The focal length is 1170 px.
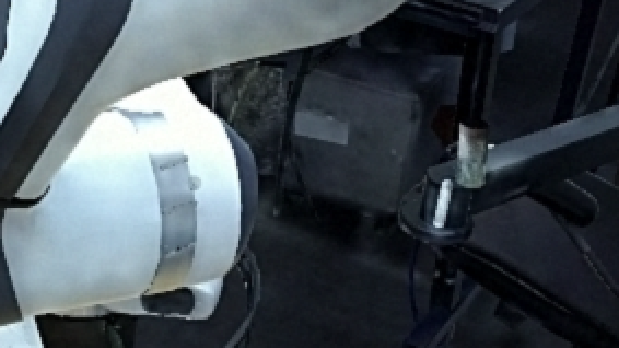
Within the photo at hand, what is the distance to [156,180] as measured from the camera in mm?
549

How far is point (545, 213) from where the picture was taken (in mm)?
1916

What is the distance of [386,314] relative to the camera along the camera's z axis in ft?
8.450

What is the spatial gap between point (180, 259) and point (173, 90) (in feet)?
0.289

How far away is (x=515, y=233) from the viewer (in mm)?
1825

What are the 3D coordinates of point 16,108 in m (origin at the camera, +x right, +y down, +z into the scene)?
(-0.111, -0.025, 0.441)

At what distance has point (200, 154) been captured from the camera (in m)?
0.565

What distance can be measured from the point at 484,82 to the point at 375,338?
2.285ft

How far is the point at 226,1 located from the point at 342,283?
2.297 metres

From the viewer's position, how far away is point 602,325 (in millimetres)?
1698

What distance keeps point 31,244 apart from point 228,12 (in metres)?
0.169

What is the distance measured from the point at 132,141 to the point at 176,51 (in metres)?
0.147

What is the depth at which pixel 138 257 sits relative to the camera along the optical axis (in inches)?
21.57

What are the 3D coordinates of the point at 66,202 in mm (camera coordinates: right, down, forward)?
(-110, 13, 522)

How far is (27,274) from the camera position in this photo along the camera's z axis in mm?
519

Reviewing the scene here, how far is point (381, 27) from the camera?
7.473 feet

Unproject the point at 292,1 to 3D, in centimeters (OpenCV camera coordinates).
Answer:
(-0.6, -5.8, 39.6)

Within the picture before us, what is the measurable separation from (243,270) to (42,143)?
247mm
